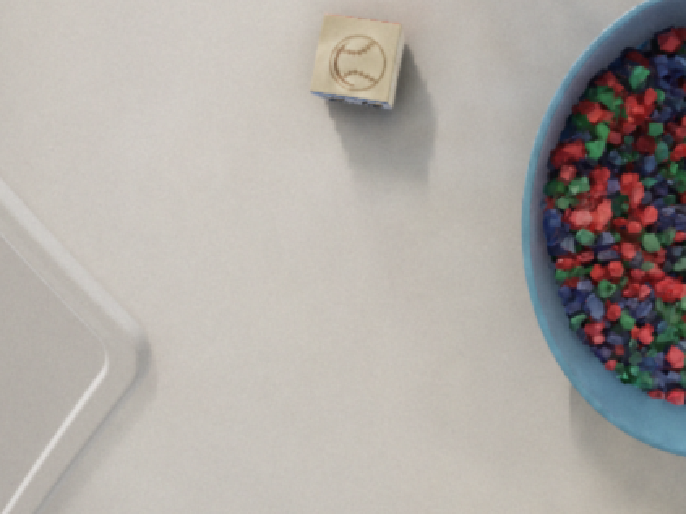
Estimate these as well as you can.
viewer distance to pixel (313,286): 276 mm
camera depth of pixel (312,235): 273 mm
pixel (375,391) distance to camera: 280 mm
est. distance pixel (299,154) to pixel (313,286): 57 mm
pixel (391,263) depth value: 270 mm
